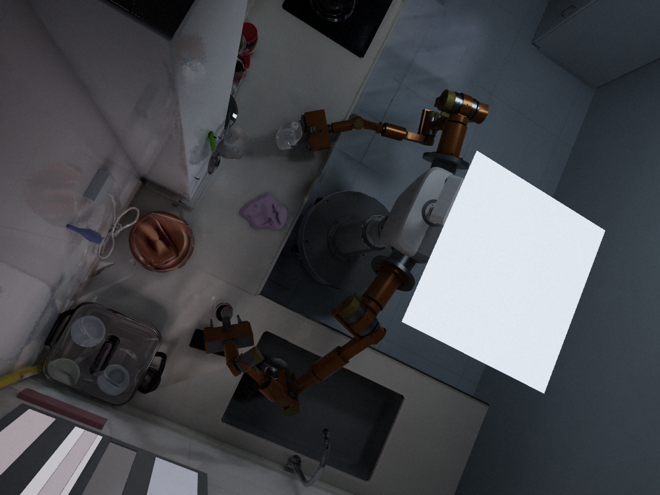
Q: From where the camera is, is the spot at pixel (x=174, y=61) the more distant one compared to the dark rectangular lidded appliance at pixel (x=155, y=379)? Return a boolean.
A: false
Q: From the camera, how far is the spot at pixel (x=263, y=46)?
A: 2.01 meters
Q: What distance is the copper coloured pot at pixel (x=162, y=235) from the camera at?
A: 1.68 meters
Q: Say which is more distant from the camera: the pink cloth at pixel (x=260, y=208) or the spot at pixel (x=421, y=177).
A: the pink cloth at pixel (x=260, y=208)
